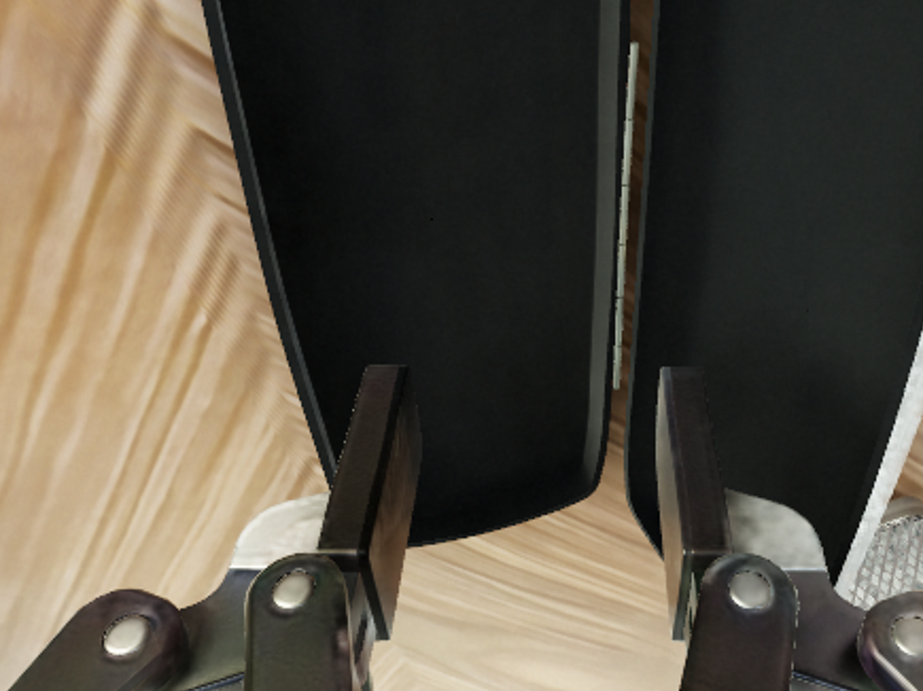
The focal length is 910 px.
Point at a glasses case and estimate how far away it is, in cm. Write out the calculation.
Position in the image: (372, 98)
Endpoints: (238, 168), (631, 119)
Apparent span = sqrt((631 - 238)^2 + (168 - 119)^2) = 396 px
True span: about 6.3 cm
Depth = focal length * true span / apparent span = 910 * 6.3 / 396 = 14.5 cm
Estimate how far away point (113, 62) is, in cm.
15.3
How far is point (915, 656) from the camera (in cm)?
10.3
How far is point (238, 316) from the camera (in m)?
0.191
